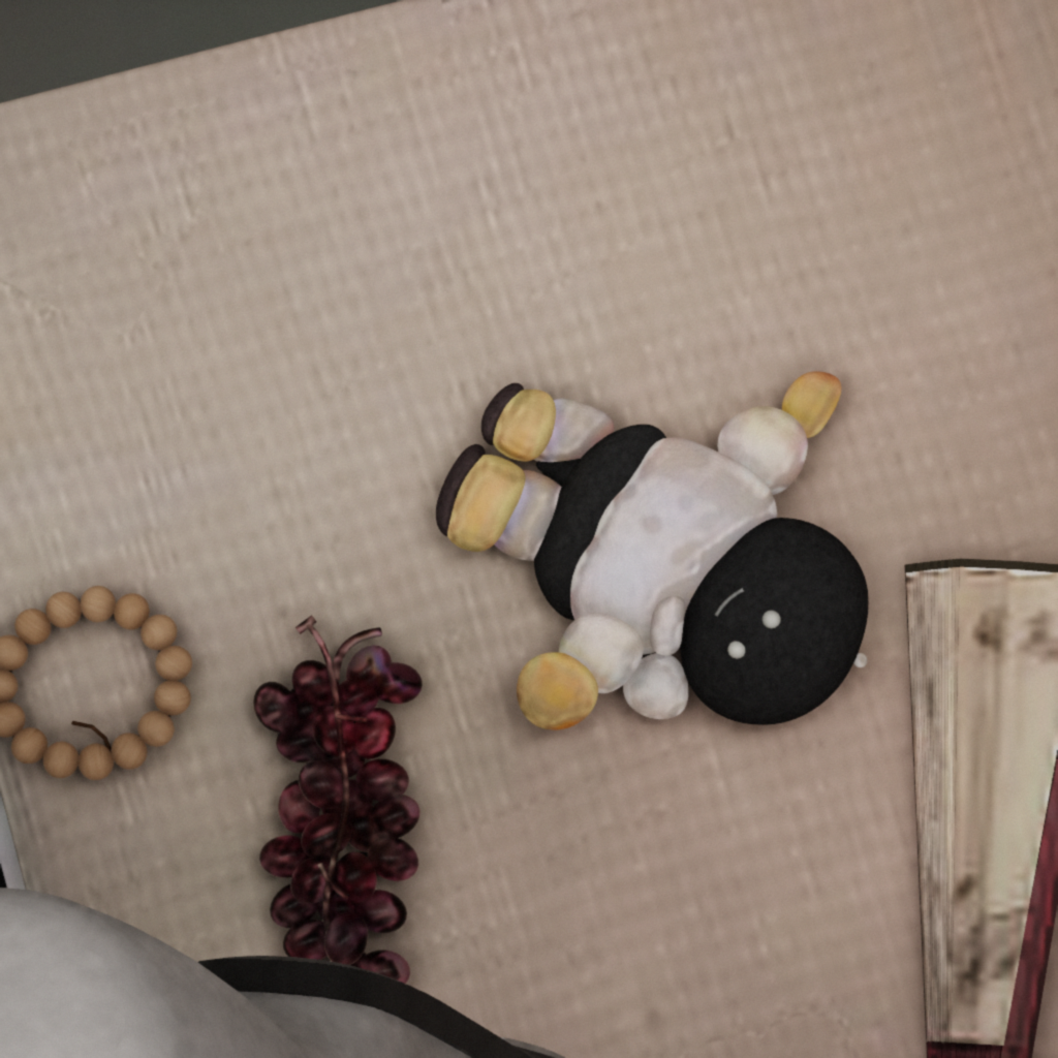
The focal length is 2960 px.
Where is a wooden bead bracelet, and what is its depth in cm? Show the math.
Pixel: (36, 621)
Edges: (96, 586), (96, 780)
Span in the image = 780 - 586 = 194 px
Real span ≈ 7.8 cm
Distance = focal length × real span / span in the image = 2960 × 7.8 / 194 = 119.0 cm
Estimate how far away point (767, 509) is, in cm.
116.5
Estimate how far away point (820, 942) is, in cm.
119.0
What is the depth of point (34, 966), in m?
0.573
